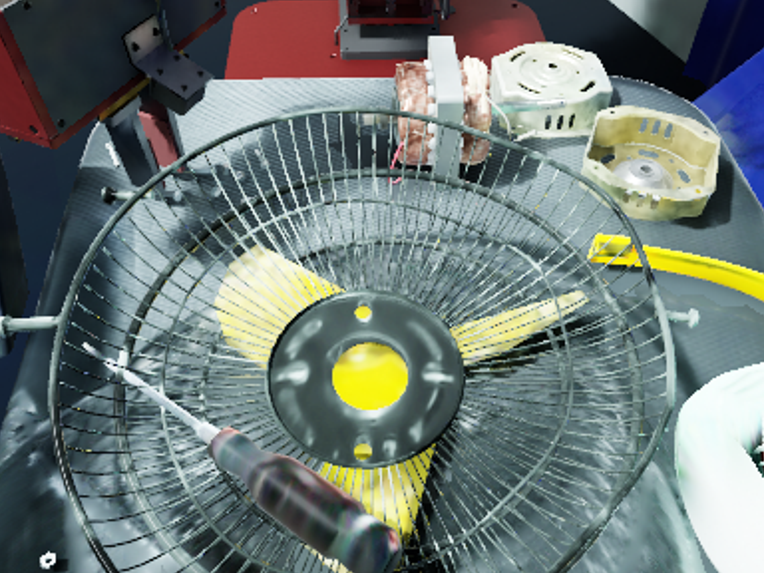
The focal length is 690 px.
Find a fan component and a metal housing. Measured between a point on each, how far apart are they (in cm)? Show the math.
Fan component: at (438, 351), depth ≈ 37.4 cm
Metal housing: at (687, 154), depth ≈ 52.3 cm
Difference in the image plane ≈ 23.1 cm
Depth difference = 52.3 - 37.4 = 14.9 cm
Straight-line distance = √(difference in the image plane² + depth difference²) = √(23.1² + 14.9²) = 27.5 cm
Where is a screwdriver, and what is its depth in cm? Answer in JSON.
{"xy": [297, 492], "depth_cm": 29.7}
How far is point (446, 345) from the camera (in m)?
0.376
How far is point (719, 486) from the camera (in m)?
0.296
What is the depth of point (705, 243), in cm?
47.3
